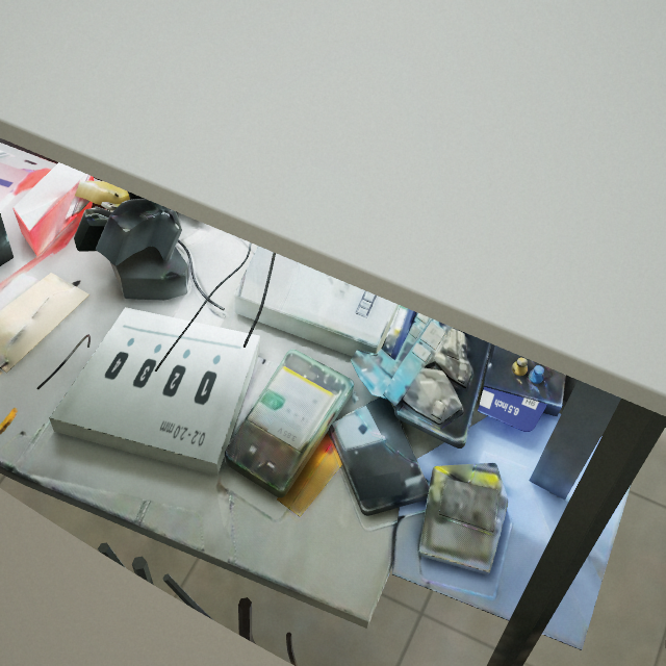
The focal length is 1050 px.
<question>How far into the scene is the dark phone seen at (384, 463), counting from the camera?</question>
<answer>112 cm</answer>
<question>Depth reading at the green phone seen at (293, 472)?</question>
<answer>110 cm</answer>
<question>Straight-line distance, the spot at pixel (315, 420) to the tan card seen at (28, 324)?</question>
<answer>35 cm</answer>
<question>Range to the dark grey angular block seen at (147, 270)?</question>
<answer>121 cm</answer>
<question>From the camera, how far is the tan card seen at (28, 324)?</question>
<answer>120 cm</answer>
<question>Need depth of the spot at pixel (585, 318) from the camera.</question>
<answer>55 cm</answer>
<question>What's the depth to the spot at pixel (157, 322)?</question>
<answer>118 cm</answer>
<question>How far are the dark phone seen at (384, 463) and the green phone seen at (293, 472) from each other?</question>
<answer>10 cm</answer>
